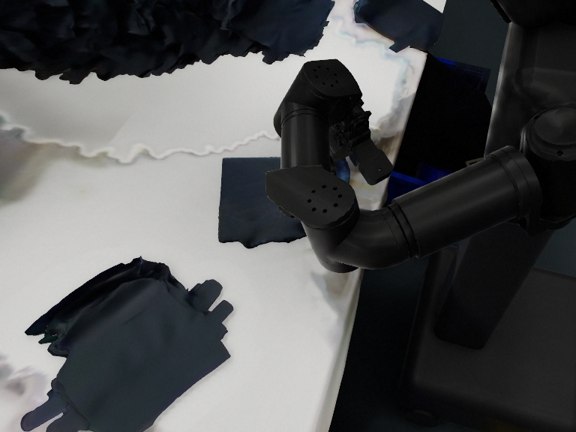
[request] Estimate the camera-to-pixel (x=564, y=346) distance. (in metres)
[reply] 1.53
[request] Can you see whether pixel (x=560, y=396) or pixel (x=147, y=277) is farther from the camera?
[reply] pixel (x=560, y=396)
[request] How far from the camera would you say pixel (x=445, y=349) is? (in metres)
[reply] 1.54
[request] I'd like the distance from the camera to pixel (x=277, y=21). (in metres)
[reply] 1.58
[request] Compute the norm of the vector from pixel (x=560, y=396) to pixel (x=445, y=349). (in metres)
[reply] 0.30
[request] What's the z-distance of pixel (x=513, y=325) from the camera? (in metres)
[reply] 1.57
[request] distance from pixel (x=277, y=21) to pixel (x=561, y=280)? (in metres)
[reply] 1.07
